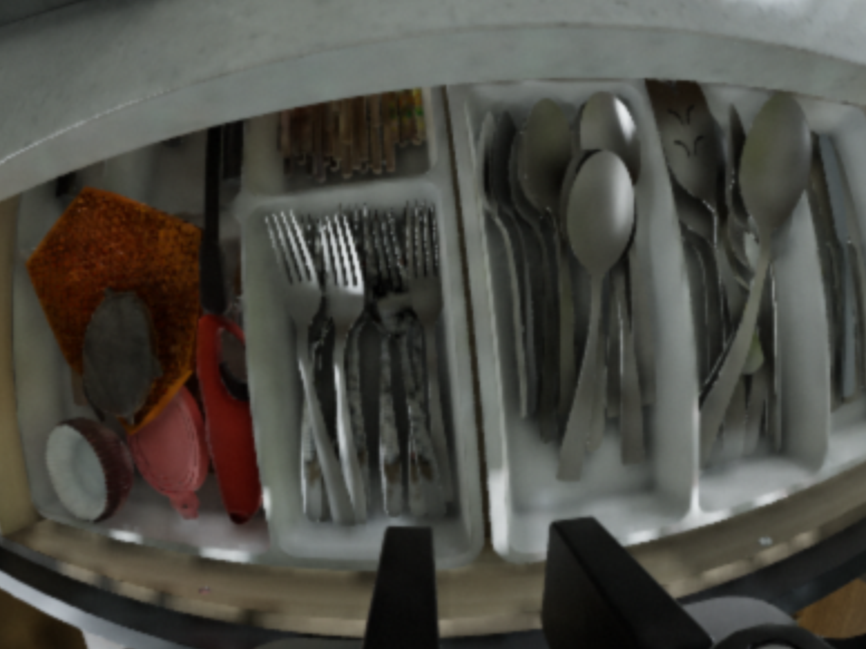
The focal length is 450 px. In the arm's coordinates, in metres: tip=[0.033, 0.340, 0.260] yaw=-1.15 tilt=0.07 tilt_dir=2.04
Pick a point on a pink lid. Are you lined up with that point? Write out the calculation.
Pink lid: at (179, 458)
Spot straight below the gripper: (469, 412)
Error right in the picture: about -0.193 m
Error up in the picture: about -0.047 m
Picture right, in the arm's axes = (cos(yaw), sin(yaw)) = (cos(-1.15), sin(-1.15)) = (0.408, -0.913)
Picture up, in the arm's axes = (-sin(yaw), cos(yaw)) = (0.913, 0.408)
Move = error right * picture right + error up * picture up = -0.193 * (0.408, -0.913) + (-0.047) * (0.913, 0.408) = (-0.122, 0.157) m
New position = tip + move = (0.033, 0.340) + (-0.122, 0.157) = (-0.089, 0.497) m
Distance to move = sqrt((-0.122)^2 + 0.157^2) = 0.199 m
Lined up (within 0.02 m)? 0.199 >= 0.02, so no
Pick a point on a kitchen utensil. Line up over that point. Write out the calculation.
Kitchen utensil: at (217, 391)
Spot straight below the gripper: (469, 412)
Error right in the picture: about -0.149 m
Error up in the picture: about 0.005 m
Picture right, in the arm's axes = (cos(yaw), sin(yaw)) = (cos(-1.15), sin(-1.15)) = (0.408, -0.913)
Picture up, in the arm's axes = (-sin(yaw), cos(yaw)) = (0.913, 0.408)
Move = error right * picture right + error up * picture up = -0.149 * (0.408, -0.913) + 0.005 * (0.913, 0.408) = (-0.056, 0.138) m
New position = tip + move = (0.033, 0.340) + (-0.056, 0.138) = (-0.023, 0.478) m
Distance to move = sqrt((-0.056)^2 + 0.138^2) = 0.149 m
Lined up already (within 0.02 m)? 0.149 >= 0.02, so no
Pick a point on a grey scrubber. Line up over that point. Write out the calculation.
Grey scrubber: at (114, 351)
Spot straight below the gripper: (469, 412)
Error right in the picture: about -0.242 m
Error up in the picture: about 0.025 m
Picture right, in the arm's axes = (cos(yaw), sin(yaw)) = (cos(-1.15), sin(-1.15)) = (0.408, -0.913)
Picture up, in the arm's axes = (-sin(yaw), cos(yaw)) = (0.913, 0.408)
Move = error right * picture right + error up * picture up = -0.242 * (0.408, -0.913) + 0.025 * (0.913, 0.408) = (-0.076, 0.231) m
New position = tip + move = (0.033, 0.340) + (-0.076, 0.231) = (-0.043, 0.571) m
Distance to move = sqrt((-0.076)^2 + 0.231^2) = 0.243 m
Lined up already (within 0.02 m)? 0.243 >= 0.02, so no
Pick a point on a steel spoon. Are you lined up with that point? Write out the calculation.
Steel spoon: at (597, 192)
Spot straight below the gripper: (469, 412)
Error right in the picture: about 0.075 m
Error up in the picture: about 0.121 m
Picture right, in the arm's axes = (cos(yaw), sin(yaw)) = (cos(-1.15), sin(-1.15)) = (0.408, -0.913)
Picture up, in the arm's axes = (-sin(yaw), cos(yaw)) = (0.913, 0.408)
Move = error right * picture right + error up * picture up = 0.075 * (0.408, -0.913) + 0.121 * (0.913, 0.408) = (0.141, -0.019) m
New position = tip + move = (0.033, 0.340) + (0.141, -0.019) = (0.174, 0.321) m
Distance to move = sqrt(0.141^2 + (-0.019)^2) = 0.142 m
Lined up (within 0.02 m)? 0.142 >= 0.02, so no
